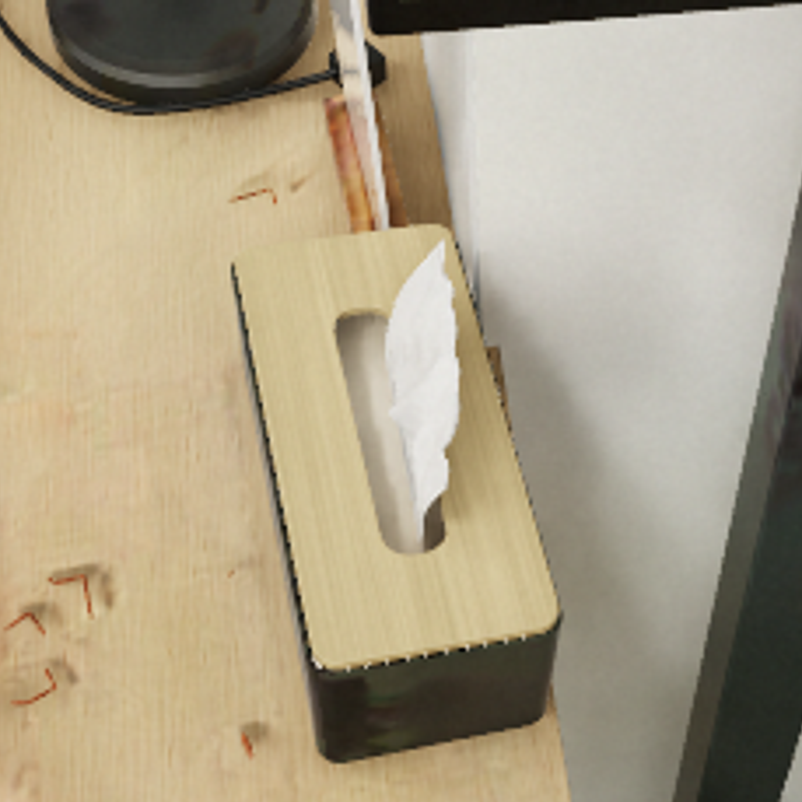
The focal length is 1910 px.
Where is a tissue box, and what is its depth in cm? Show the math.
Pixel: (288, 341)
Endpoints: (273, 464), (504, 418)
Size in pixels = √((504 - 273)² + (464 - 418)²) = 236 px
Physical size ≈ 10.0 cm
Depth = focal length × physical size / size in pixels = 1910 × 10.0 / 236 = 80.9 cm
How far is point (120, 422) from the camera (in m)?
0.91
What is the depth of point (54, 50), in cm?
105.9
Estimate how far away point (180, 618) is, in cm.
85.3
